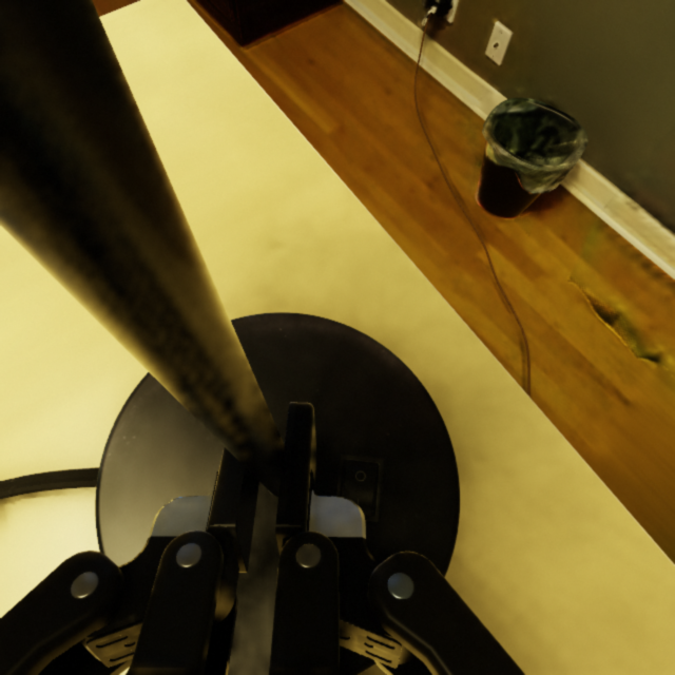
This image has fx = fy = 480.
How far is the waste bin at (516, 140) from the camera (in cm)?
130.8
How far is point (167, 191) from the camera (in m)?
0.03
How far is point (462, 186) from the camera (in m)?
1.60
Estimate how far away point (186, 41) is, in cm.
28.3
